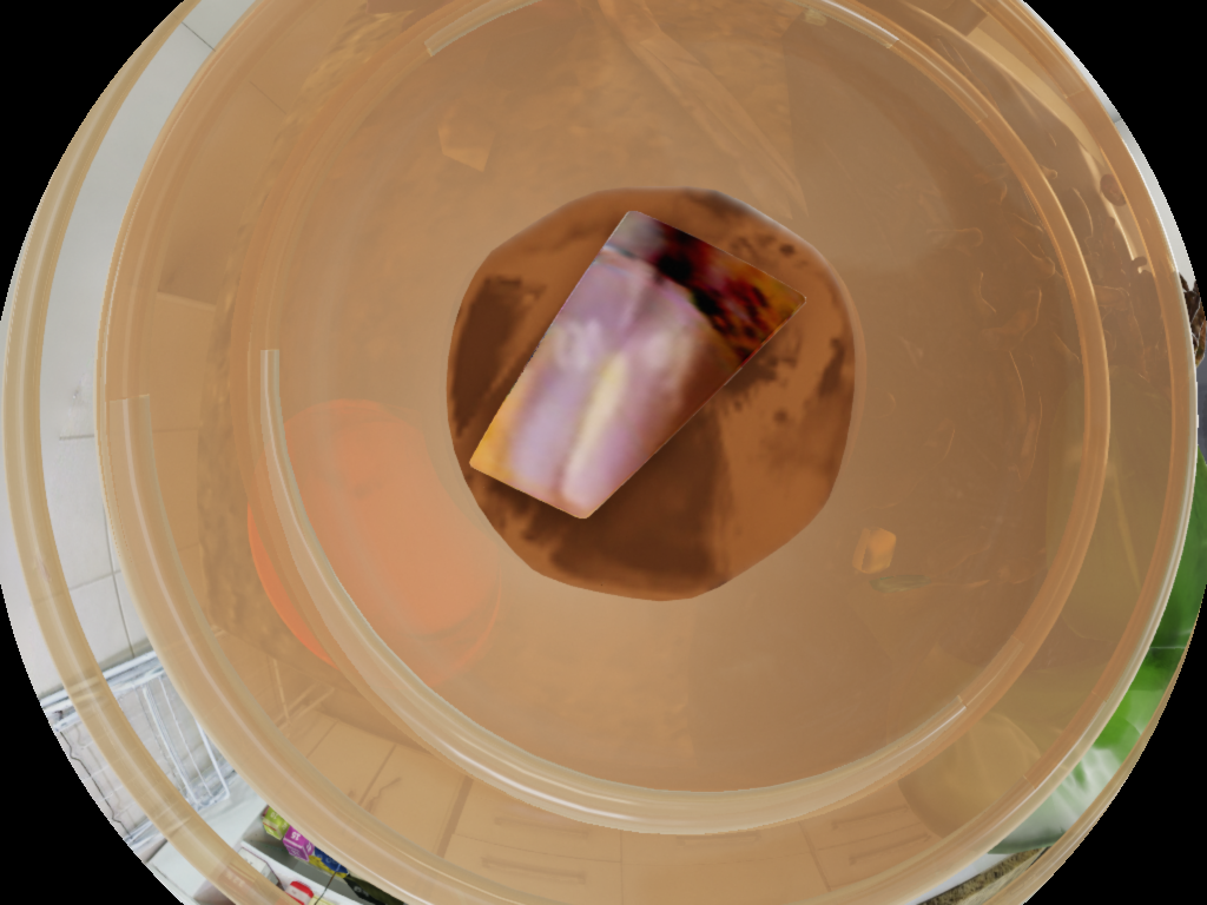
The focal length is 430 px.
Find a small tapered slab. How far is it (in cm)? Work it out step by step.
Position in the image: (547, 433)
Opposite edges: (551, 323), (691, 417)
Apparent span = sqrt((691 - 551)**2 + (417 - 323)**2) = 169 px
Actual span ~ 2.6 cm
Depth = focal length * actual span / apparent span = 430 * 2.6 / 169 = 6.6 cm
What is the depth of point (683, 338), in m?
0.063
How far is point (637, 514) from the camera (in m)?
0.073
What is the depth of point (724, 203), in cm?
6.3
